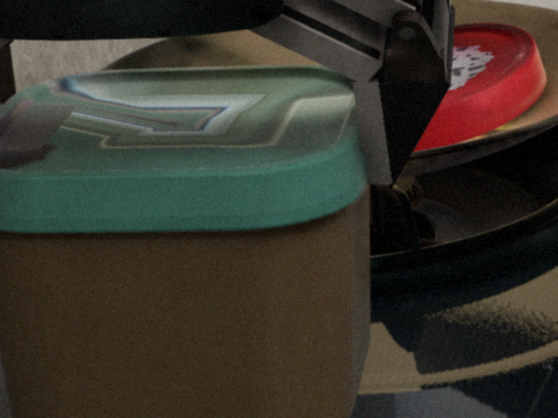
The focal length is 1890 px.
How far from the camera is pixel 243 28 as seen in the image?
0.41 m

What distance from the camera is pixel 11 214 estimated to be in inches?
17.33

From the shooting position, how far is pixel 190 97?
0.50 meters

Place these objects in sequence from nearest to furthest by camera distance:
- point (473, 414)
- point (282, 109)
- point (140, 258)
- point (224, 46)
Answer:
point (140, 258)
point (282, 109)
point (473, 414)
point (224, 46)

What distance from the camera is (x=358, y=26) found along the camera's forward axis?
43.7cm

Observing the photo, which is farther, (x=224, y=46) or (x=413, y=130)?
(x=224, y=46)

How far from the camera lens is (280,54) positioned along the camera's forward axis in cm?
78.8

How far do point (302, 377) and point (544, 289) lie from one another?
17.3cm

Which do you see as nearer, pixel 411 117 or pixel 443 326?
pixel 411 117

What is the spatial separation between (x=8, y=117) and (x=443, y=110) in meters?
0.24

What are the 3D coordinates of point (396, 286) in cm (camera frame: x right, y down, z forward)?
(3.8, 2.5, 60.9)

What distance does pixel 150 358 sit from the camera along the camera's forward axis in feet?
1.48

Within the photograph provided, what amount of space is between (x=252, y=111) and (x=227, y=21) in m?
0.07

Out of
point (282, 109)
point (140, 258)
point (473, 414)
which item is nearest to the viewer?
point (140, 258)

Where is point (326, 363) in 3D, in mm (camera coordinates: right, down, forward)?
(11, 37, 455)

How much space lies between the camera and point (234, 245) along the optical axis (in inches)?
17.21

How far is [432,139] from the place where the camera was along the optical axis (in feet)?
2.28

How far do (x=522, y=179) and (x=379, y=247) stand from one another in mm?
78

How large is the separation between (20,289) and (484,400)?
0.482 feet

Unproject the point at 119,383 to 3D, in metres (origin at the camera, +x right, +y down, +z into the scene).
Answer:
(-0.039, 0.042, 0.455)

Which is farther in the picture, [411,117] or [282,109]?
[282,109]

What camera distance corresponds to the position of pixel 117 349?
45.2 cm

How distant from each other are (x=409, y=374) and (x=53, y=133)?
0.452 feet
